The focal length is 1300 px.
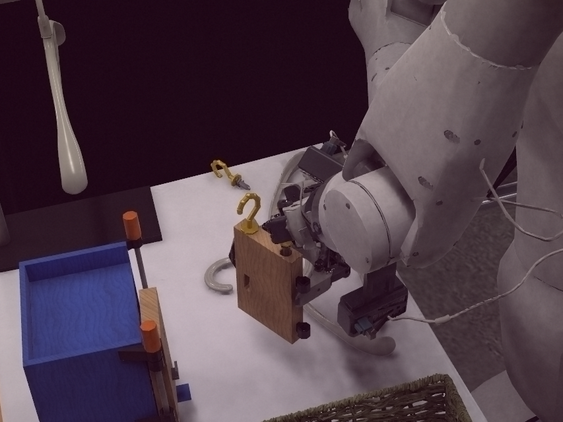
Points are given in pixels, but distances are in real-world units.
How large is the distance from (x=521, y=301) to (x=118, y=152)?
4.904 ft

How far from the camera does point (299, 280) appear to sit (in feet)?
4.41

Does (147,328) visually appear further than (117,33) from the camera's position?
No

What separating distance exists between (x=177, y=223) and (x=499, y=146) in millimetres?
813

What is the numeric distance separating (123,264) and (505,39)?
2.034 feet

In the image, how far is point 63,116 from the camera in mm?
1462

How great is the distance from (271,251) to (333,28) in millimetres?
1485

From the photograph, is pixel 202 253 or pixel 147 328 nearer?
pixel 147 328

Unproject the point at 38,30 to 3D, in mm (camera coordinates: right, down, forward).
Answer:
(-484, -360, 2584)

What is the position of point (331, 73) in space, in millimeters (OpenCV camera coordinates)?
(108, -299, 2815)

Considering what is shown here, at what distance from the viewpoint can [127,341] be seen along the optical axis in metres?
1.25

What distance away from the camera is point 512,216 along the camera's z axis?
2751mm

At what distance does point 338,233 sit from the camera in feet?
3.49

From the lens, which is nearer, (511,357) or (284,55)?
(511,357)

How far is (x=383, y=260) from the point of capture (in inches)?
40.98

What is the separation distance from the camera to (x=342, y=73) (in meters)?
2.83

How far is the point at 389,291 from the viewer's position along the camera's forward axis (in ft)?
3.98
